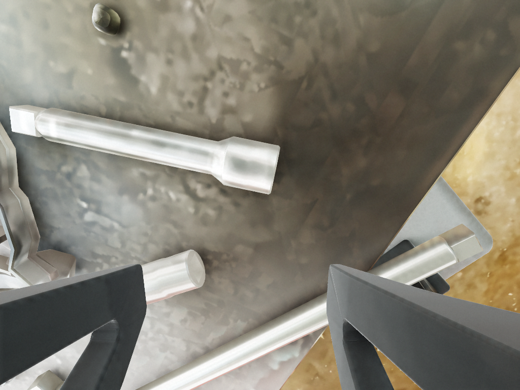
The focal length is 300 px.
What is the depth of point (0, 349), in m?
0.036
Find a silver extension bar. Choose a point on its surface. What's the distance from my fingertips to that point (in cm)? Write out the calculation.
Where the fingertips would meet: pixel (236, 286), depth ≈ 7.8 cm
Silver extension bar: pixel (245, 158), depth ≈ 13.3 cm
Forward = object depth − fingertip depth = 13.3 − 7.8 = 5.5 cm
Right of the fingertips ≈ 0.0 cm
Down from the fingertips ≈ -4.0 cm
Straight-line distance = √(forward² + right² + down²) = √(5.5² + 0.0² + (-4.0)²) = 6.8 cm
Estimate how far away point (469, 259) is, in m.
0.759
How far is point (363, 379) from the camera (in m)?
0.057
